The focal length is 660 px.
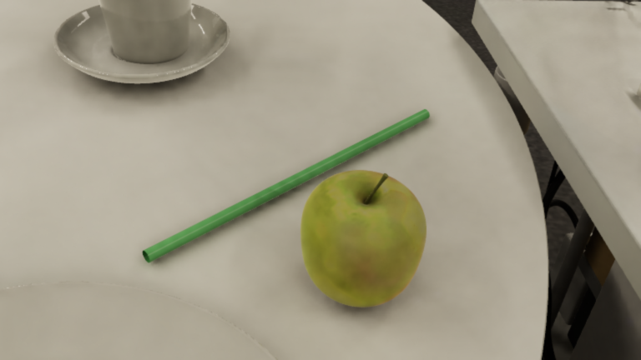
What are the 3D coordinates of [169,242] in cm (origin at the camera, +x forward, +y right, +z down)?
(38.5, -8.8, 3.6)

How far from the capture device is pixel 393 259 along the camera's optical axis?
329 millimetres

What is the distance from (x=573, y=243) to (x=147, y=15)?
551mm

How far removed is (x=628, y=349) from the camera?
0.475m

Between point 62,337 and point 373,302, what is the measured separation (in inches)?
6.05

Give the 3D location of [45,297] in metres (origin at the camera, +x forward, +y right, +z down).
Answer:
(0.319, -0.132, 0.056)

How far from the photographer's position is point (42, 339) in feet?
1.012

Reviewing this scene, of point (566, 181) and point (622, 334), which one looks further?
point (566, 181)

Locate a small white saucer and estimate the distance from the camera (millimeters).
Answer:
(95,47), 559 millimeters

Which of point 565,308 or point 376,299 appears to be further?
point 565,308

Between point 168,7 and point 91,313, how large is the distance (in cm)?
27.9

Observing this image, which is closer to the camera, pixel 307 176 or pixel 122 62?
pixel 307 176

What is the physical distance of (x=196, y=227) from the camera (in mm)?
396

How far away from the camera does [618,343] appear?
48.8 centimetres

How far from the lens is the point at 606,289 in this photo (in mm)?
505

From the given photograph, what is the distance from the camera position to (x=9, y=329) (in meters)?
0.309

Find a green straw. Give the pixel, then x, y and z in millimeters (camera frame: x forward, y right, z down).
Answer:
(168, 246), at (384, -88, 38)

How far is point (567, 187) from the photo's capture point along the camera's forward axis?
1674mm

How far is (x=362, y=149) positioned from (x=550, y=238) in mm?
1166
